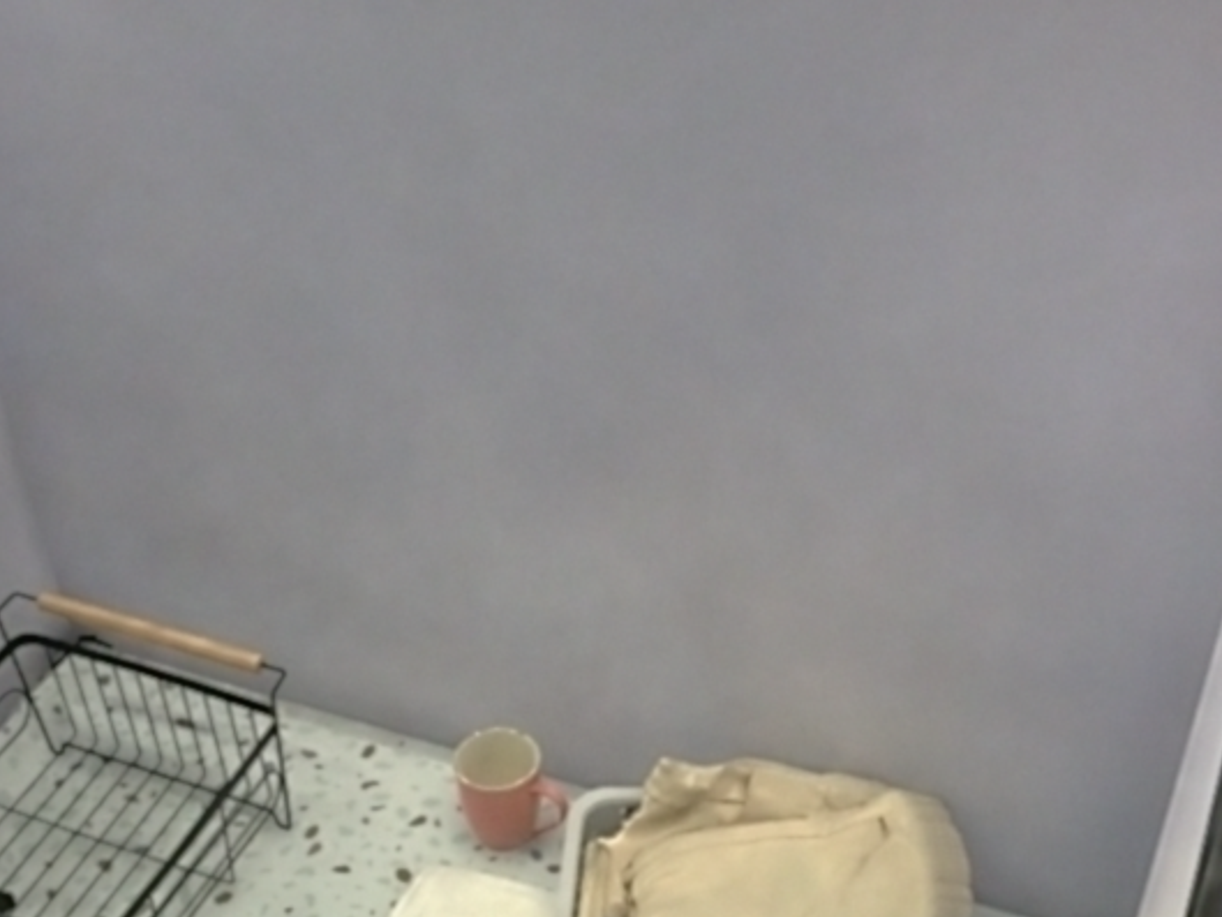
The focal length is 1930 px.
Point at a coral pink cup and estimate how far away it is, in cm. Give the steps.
Position in the image: (502, 756)
Edge pixels: (477, 732), (531, 840)
Span in pixels = sqrt((531 - 477)**2 + (840 - 732)**2) = 121 px
Physical span ~ 11.7 cm
Depth = focal length * physical span / span in pixels = 1930 * 11.7 / 121 = 186.6 cm
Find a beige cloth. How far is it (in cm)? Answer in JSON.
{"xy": [814, 869], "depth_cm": 167.2}
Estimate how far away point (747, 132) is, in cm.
138.4
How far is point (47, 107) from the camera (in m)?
1.642
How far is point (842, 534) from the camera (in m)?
1.596
